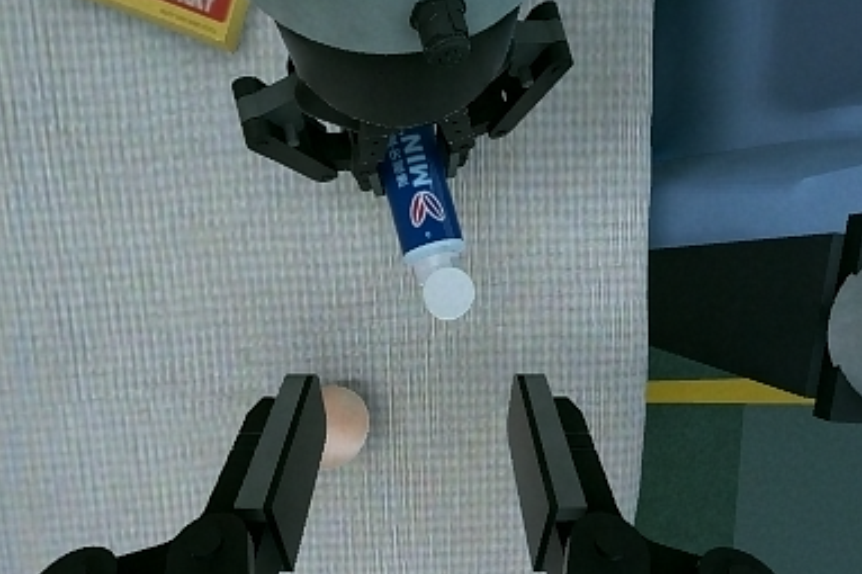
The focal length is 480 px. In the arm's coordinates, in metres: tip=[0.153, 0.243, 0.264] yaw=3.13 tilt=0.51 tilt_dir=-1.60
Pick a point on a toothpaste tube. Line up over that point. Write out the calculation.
Toothpaste tube: pixel (421, 169)
Going straight down, the gripper lands at: (422, 311)
Offset right in the picture ~ 0.000 m
Offset up in the picture ~ 0.086 m
Picture right, in the arm's axes = (cos(yaw), sin(yaw)) = (cos(3.13), sin(3.13)) = (-1.000, 0.012)
Picture up, in the arm's axes = (-sin(yaw), cos(yaw)) = (-0.012, -1.000)
Move = offset right * picture right + offset up * picture up = 0.000 * (-1.000, 0.012) + 0.086 * (-0.012, -1.000) = (-0.001, -0.086) m
Goal = tip + move = (0.153, 0.243) + (-0.001, -0.086) = (0.152, 0.157) m
Length of the move = sqrt((-0.001)**2 + (-0.086)**2) = 0.086 m
Lined up to begin with (within 0.02 m)? 0.086 >= 0.02, so no
